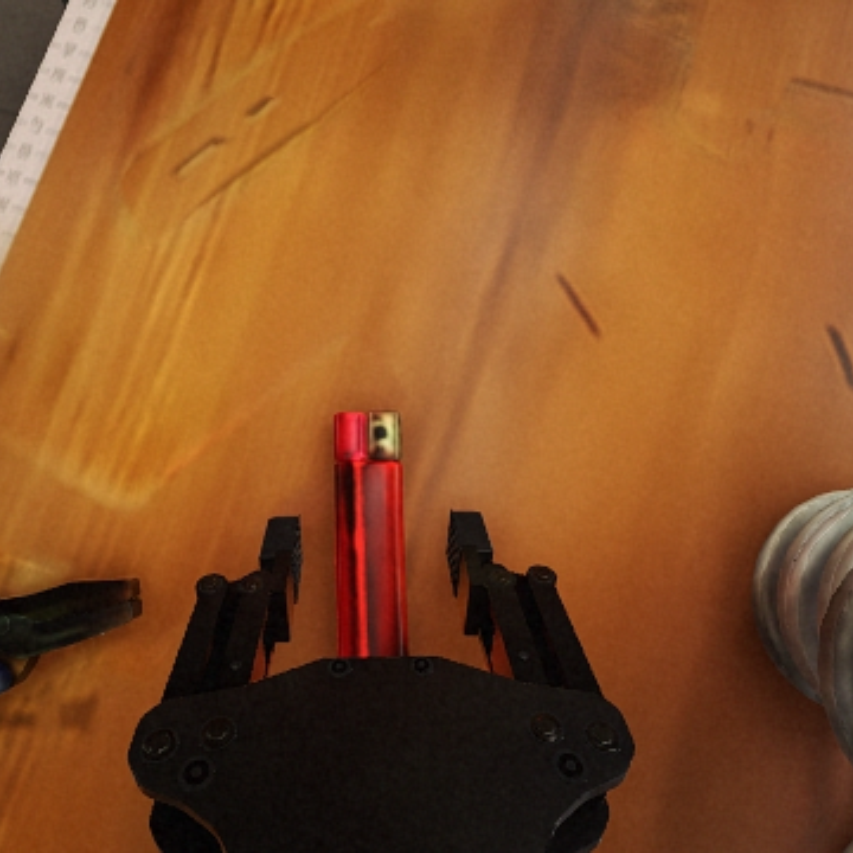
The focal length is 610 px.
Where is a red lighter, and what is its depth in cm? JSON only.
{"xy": [358, 546], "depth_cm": 17.9}
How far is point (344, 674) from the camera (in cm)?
12.0
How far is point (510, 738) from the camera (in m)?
0.109
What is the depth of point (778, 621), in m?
0.182
